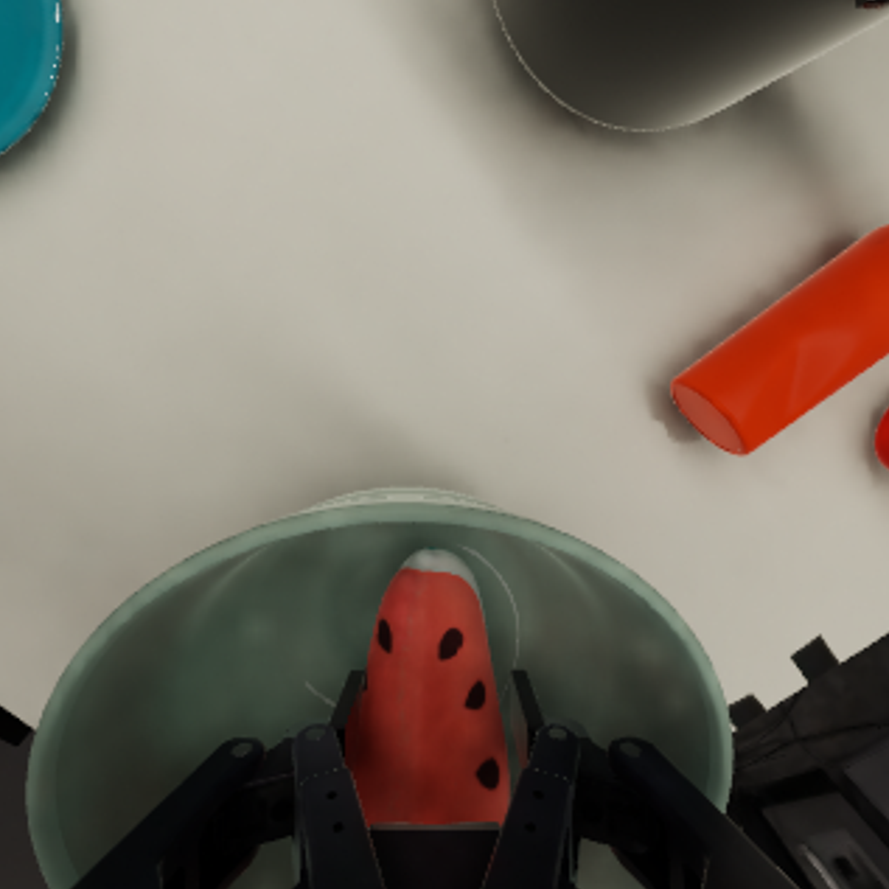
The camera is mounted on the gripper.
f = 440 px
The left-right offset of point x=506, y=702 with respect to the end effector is 2.8 cm to the right.
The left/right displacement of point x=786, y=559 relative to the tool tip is 15.9 cm to the right.
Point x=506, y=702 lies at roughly 18.0 cm from the camera.
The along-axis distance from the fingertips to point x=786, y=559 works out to 2.6 cm.
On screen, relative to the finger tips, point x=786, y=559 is higher.
